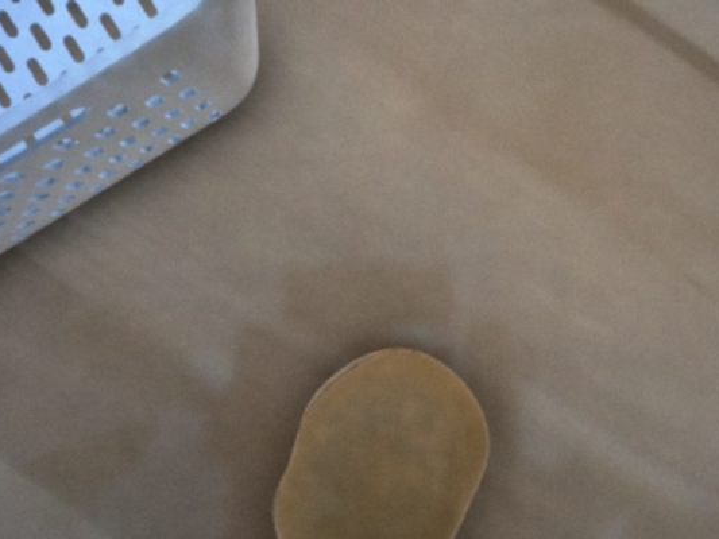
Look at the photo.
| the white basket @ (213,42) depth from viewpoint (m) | 0.133 |
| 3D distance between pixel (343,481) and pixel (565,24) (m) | 0.131 |
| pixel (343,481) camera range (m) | 0.159 |
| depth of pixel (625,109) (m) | 0.200 |
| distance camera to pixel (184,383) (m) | 0.199 |
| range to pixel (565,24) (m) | 0.200 |
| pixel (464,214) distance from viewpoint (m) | 0.199 |
